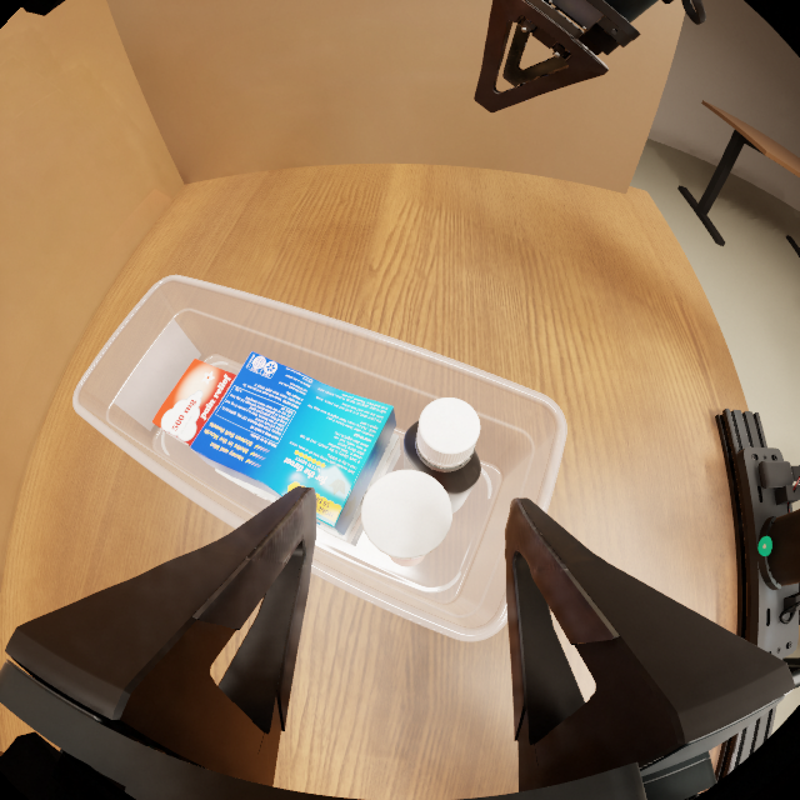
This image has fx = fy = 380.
remaining stroke from fingertips to the blue box at pixel (343, 448): 4.0 inches.
gripper tip distance to the spot at pixel (765, 499): 13.6 inches.
gripper-frame offset to the spot at pixel (524, 23): 2.1 inches right, 7.4 inches up and 4.3 inches forward.
gripper tip distance to the spot at pixel (785, 474): 14.4 inches.
the blue box at pixel (343, 448) left/right from fingers: 1.6 inches left.
